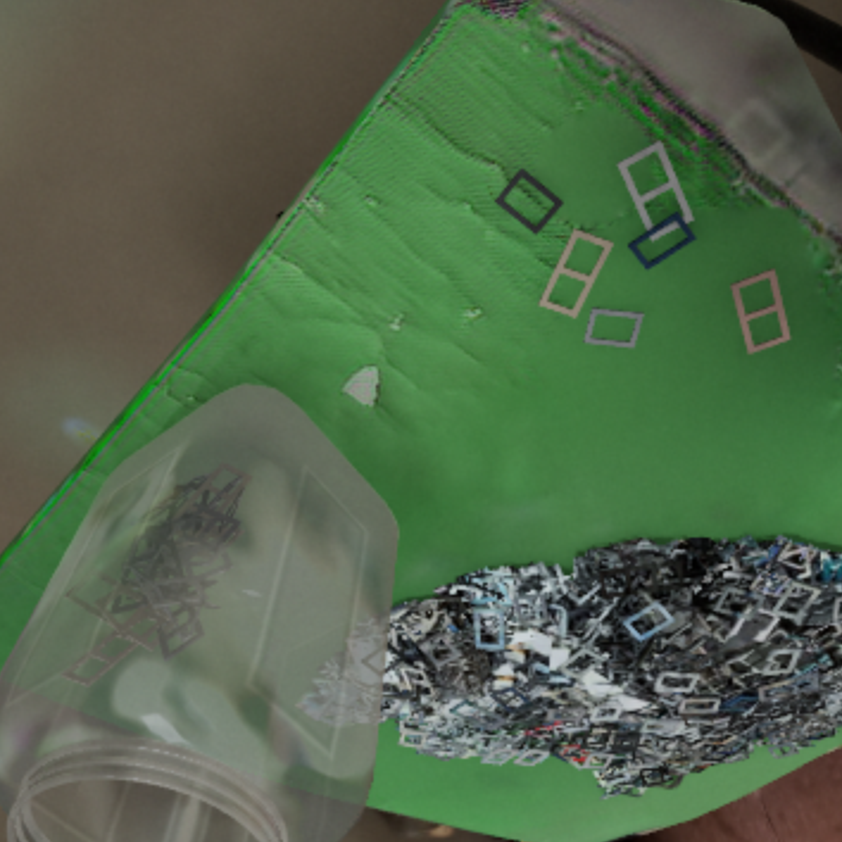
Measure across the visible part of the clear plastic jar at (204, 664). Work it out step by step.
Physical size: about 13.0 cm
Opposite edges: (50, 580), (375, 757)
Size in the image = sqrt((375 - 50)^2 + (757 - 580)^2) = 370 px
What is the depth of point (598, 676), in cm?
45.3
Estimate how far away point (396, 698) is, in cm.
48.4
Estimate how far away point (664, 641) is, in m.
0.44
